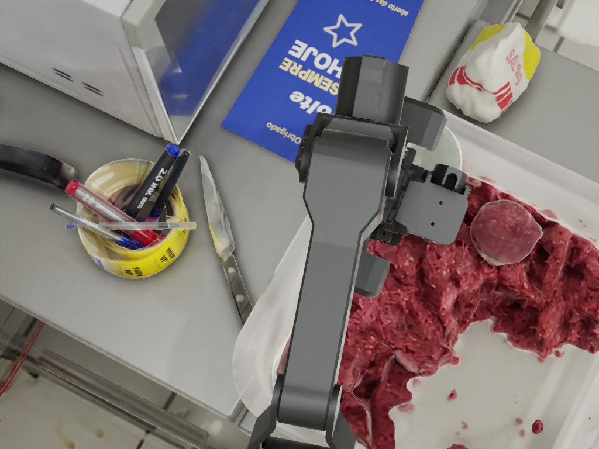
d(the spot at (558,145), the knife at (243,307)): 0.43 m
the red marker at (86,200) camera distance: 1.26 m
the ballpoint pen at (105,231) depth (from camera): 1.27 m
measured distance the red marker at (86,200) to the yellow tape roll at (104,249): 0.06 m
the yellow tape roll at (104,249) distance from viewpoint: 1.27 m
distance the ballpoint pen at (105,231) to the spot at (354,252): 0.47 m
